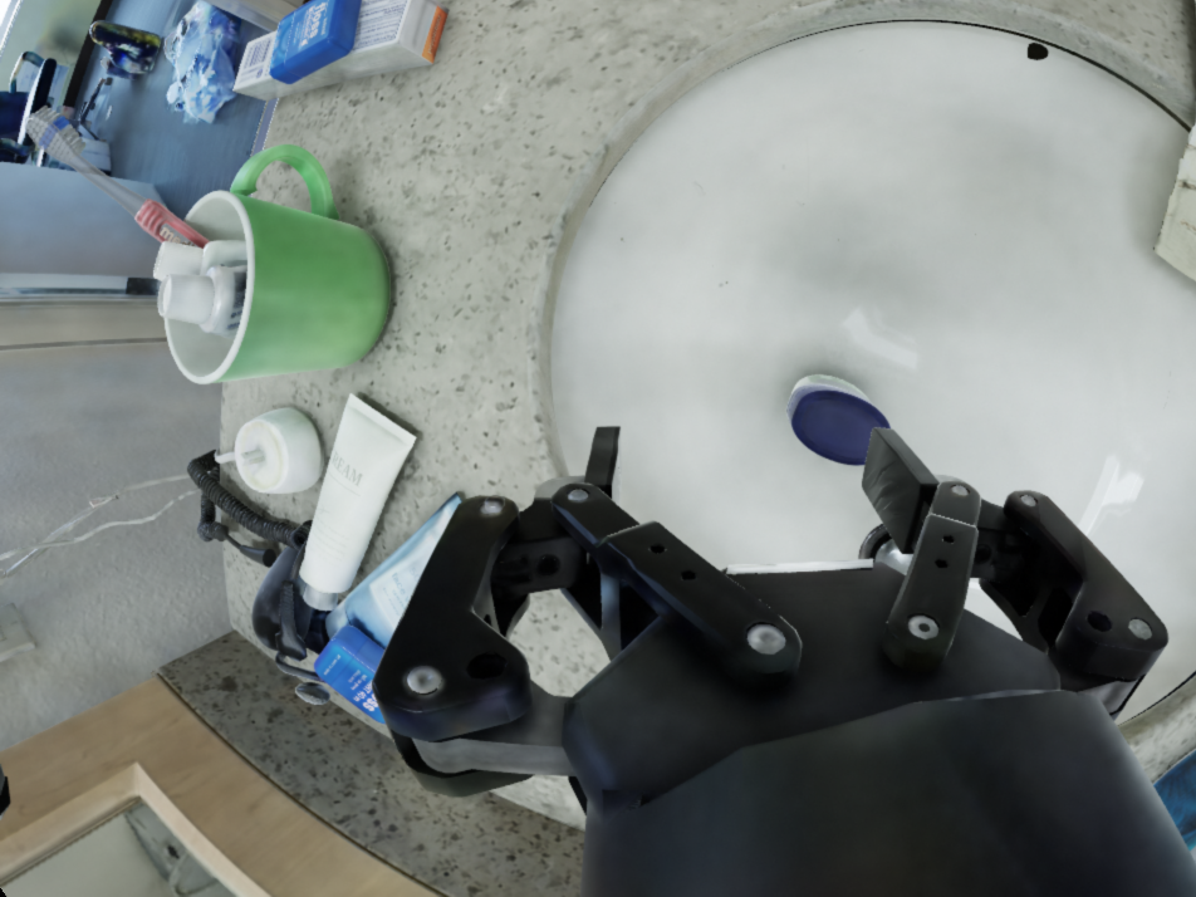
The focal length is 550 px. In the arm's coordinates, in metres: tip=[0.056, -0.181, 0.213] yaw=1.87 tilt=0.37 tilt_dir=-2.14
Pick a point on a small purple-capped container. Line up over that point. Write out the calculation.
Small purple-capped container: at (841, 437)
Going straight down, the gripper lands at: (764, 401)
Error right in the picture ≈ 0.042 m
Error up in the picture ≈ -0.012 m
Picture right, in the arm's axes = (cos(yaw), sin(yaw)) = (cos(1.87), sin(1.87)) = (-0.295, 0.956)
Picture up, in the arm's axes = (-sin(yaw), cos(yaw)) = (-0.956, -0.295)
Move = error right * picture right + error up * picture up = 0.042 * (-0.295, 0.956) + (-0.012) * (-0.956, -0.295) = (-0.001, 0.044) m
Target = tip + move = (0.056, -0.181) + (-0.001, 0.044) = (0.055, -0.137) m
Length of the move = sqrt((-0.001)^2 + 0.044^2) = 0.044 m
Lined up already (within 0.02 m)? 0.044 >= 0.02, so no
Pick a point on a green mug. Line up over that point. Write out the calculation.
Green mug: at (319, 289)
Going straight down, the gripper lands at: (764, 401)
Error right in the picture ≈ -0.159 m
Error up in the picture ≈ 0.053 m
Picture right, in the arm's axes = (cos(yaw), sin(yaw)) = (cos(1.87), sin(1.87)) = (-0.295, 0.956)
Picture up, in the arm's axes = (-sin(yaw), cos(yaw)) = (-0.956, -0.295)
Move = error right * picture right + error up * picture up = -0.159 * (-0.295, 0.956) + 0.053 * (-0.956, -0.295) = (-0.004, -0.168) m
Target = tip + move = (0.056, -0.181) + (-0.004, -0.168) = (0.052, -0.349) m
Length of the move = sqrt((-0.004)^2 + (-0.168)^2) = 0.168 m
Lined up already (within 0.02 m)? 0.168 >= 0.02, so no
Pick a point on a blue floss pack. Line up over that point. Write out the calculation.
Blue floss pack: at (295, 42)
Going straight down, the gripper lands at: (764, 401)
Error right in the picture ≈ -0.207 m
Error up in the picture ≈ 0.184 m
Picture right, in the arm's axes = (cos(yaw), sin(yaw)) = (cos(1.87), sin(1.87)) = (-0.295, 0.956)
Picture up, in the arm's axes = (-sin(yaw), cos(yaw)) = (-0.956, -0.295)
Move = error right * picture right + error up * picture up = -0.207 * (-0.295, 0.956) + 0.184 * (-0.956, -0.295) = (-0.115, -0.252) m
Target = tip + move = (0.056, -0.181) + (-0.115, -0.252) = (-0.059, -0.433) m
Length of the move = sqrt((-0.115)^2 + (-0.252)^2) = 0.277 m
Lined up already (within 0.02 m)? 0.277 >= 0.02, so no
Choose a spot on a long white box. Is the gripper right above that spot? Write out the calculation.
Long white box: at (396, 14)
Going straight down, the gripper lands at: (764, 401)
Error right in the picture ≈ -0.154 m
Error up in the picture ≈ 0.188 m
Picture right, in the arm's axes = (cos(yaw), sin(yaw)) = (cos(1.87), sin(1.87)) = (-0.295, 0.956)
Picture up, in the arm's axes = (-sin(yaw), cos(yaw)) = (-0.956, -0.295)
Move = error right * picture right + error up * picture up = -0.154 * (-0.295, 0.956) + 0.188 * (-0.956, -0.295) = (-0.134, -0.203) m
Target = tip + move = (0.056, -0.181) + (-0.134, -0.203) = (-0.078, -0.384) m
Length of the move = sqrt((-0.134)^2 + (-0.203)^2) = 0.243 m
Lined up (within 0.02 m)? 0.243 >= 0.02, so no
